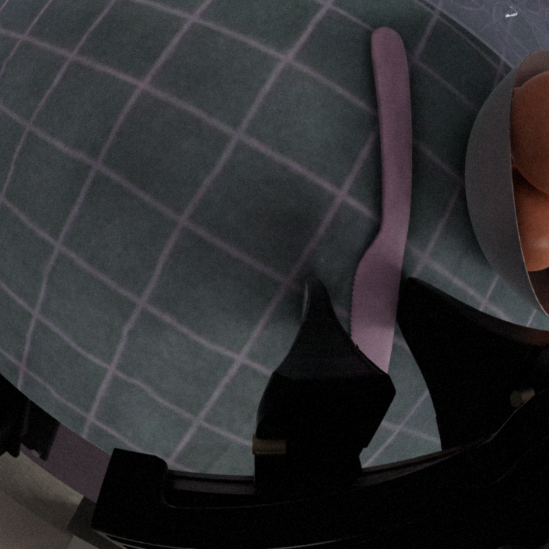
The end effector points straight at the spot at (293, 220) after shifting 29 mm to the left and 29 mm up.
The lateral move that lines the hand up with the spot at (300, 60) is 24 mm to the left.
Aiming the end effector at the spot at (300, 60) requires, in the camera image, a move up.
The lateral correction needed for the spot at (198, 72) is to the left.
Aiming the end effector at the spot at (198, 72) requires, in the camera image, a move up.
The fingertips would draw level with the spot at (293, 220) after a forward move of 11 mm.
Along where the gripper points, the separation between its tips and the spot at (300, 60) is 32 mm.
